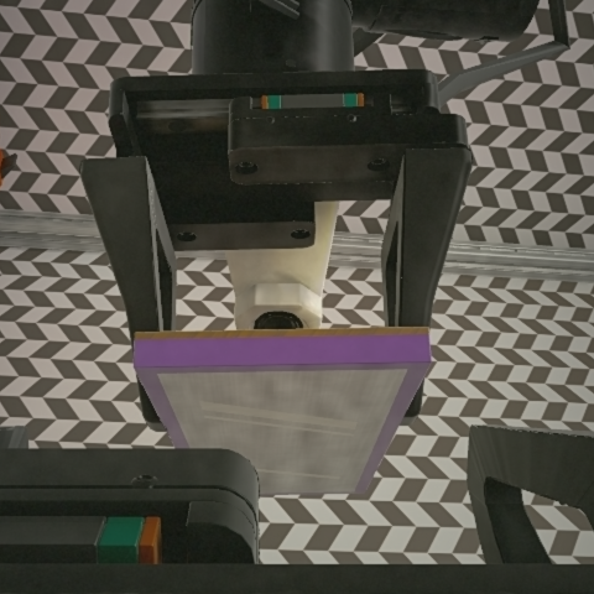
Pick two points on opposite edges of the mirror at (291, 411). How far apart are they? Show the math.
True size ≈ 7.0 cm
Edge pixels: (157, 414), (407, 409)
Apparent size = √((407 − 157)² + (414 − 409)²) = 250 px
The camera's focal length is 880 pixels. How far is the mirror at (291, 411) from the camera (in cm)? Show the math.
Depth = focal length × true size ÷ apparent size = 880 × 7.0 ÷ 250 = 24.6 cm
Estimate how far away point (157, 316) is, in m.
0.255
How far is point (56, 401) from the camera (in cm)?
78.4
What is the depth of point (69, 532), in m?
0.090
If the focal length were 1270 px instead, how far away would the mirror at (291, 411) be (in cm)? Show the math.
Depth = focal length × true size ÷ apparent size = 1270 × 7.0 ÷ 250 = 35.6 cm
